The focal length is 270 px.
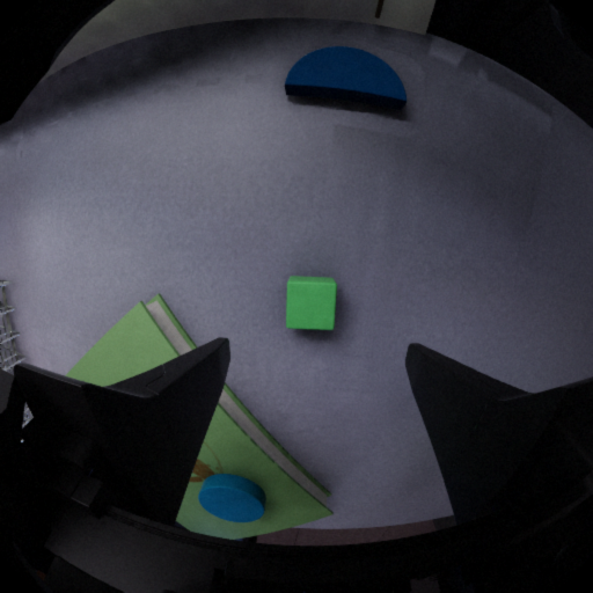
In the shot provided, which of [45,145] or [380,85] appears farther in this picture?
[45,145]

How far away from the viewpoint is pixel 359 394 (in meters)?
0.18

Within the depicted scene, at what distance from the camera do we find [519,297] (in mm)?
159

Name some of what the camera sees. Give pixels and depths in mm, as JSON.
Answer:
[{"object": "blue round disc", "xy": [222, 490], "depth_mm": 158}]

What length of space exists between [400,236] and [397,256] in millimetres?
12

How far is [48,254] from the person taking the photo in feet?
0.55

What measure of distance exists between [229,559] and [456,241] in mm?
187

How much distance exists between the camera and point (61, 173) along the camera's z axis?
0.15 m

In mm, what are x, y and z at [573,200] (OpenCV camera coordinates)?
(244, -84, 136)

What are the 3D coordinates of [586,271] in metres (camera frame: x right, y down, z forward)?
(0.275, -0.024, 0.149)

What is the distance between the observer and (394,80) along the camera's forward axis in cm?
11.8

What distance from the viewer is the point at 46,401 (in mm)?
36

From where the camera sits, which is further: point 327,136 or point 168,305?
point 168,305

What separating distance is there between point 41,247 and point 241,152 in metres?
0.21

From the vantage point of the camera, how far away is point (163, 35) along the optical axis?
4.86 inches

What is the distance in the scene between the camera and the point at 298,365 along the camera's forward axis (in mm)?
177

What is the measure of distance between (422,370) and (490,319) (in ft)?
0.40

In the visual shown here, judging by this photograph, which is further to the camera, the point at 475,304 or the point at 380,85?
the point at 475,304
